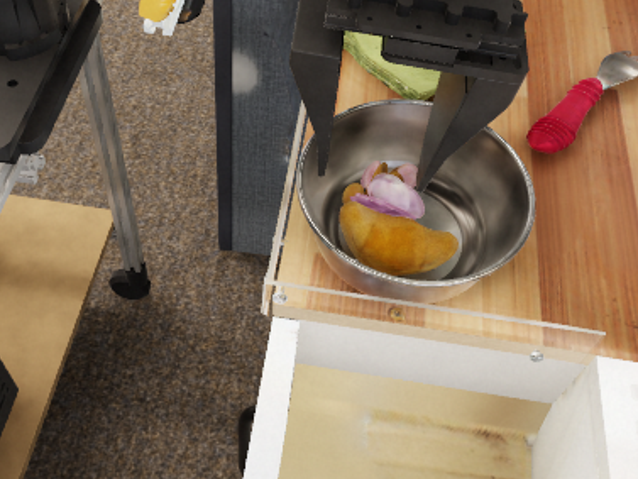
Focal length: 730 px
Q1. Is the lumpy orange-brown toy near (373,239) further away from the camera than the fork near (561,132)? (yes/no)
A1. No

Q2. Order point (486,7) and point (351,144) by distance to the camera: which is closest?
A2. Point (486,7)

Q3. Which is at less depth: point (581,82) or point (92,420)?
A3. Point (581,82)

Q4. How much distance separates the camera from point (165,420) (metres)?
A4. About 0.867m

